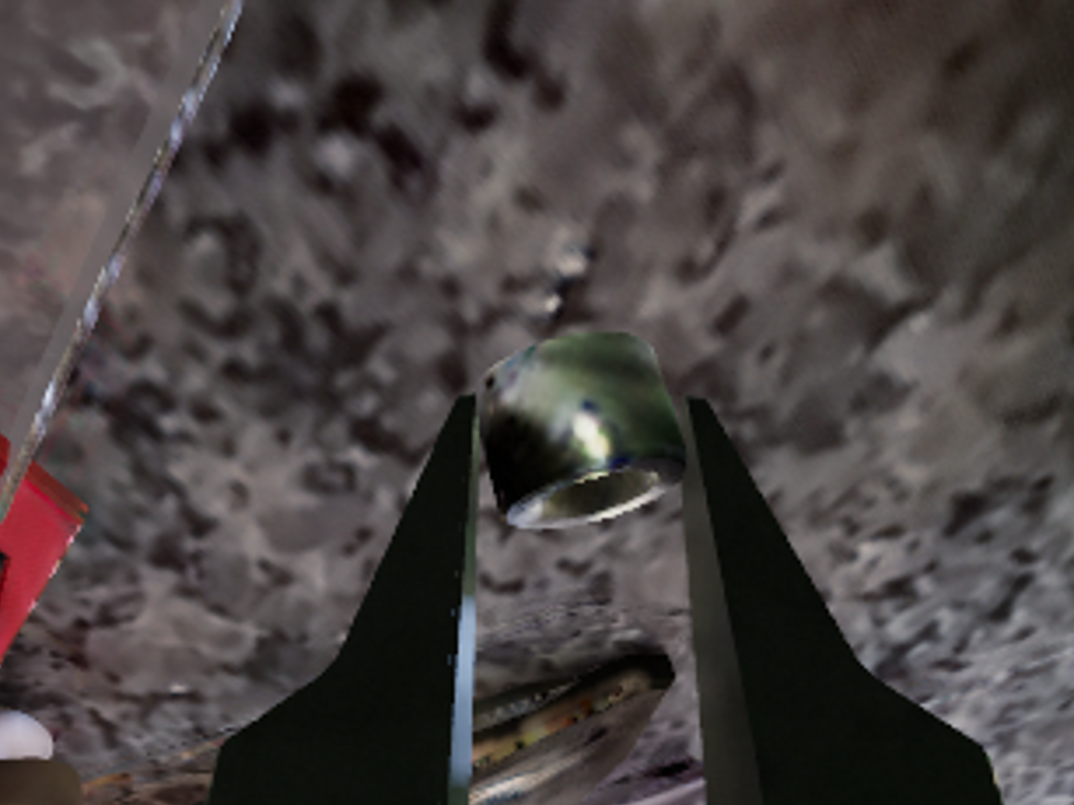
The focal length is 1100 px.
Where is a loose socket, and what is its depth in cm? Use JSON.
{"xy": [554, 414], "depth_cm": 8.4}
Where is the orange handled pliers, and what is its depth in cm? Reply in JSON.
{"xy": [571, 761], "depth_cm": 21.3}
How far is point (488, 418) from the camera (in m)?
0.09
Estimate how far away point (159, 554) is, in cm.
18.6
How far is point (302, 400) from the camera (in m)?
0.17
